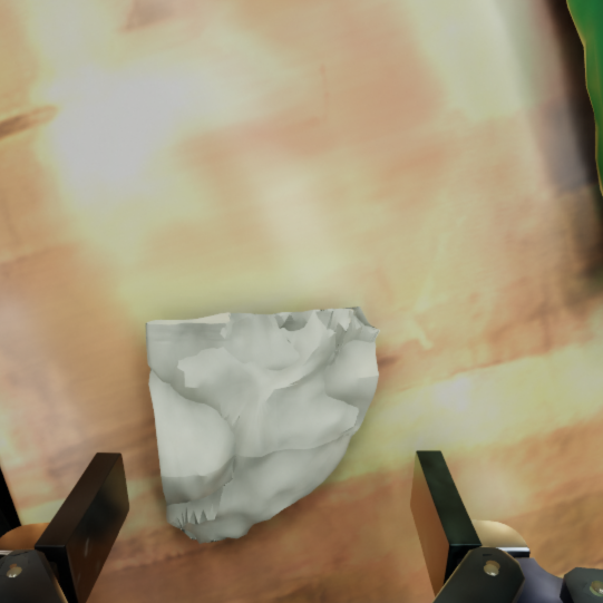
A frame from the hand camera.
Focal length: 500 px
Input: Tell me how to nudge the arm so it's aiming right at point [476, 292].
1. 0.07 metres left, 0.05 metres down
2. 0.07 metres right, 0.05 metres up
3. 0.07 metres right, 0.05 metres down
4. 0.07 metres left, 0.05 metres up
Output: 2
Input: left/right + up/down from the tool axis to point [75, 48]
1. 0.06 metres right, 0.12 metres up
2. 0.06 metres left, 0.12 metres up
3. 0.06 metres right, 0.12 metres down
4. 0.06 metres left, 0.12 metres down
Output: 2
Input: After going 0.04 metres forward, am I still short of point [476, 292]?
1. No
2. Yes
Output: 1
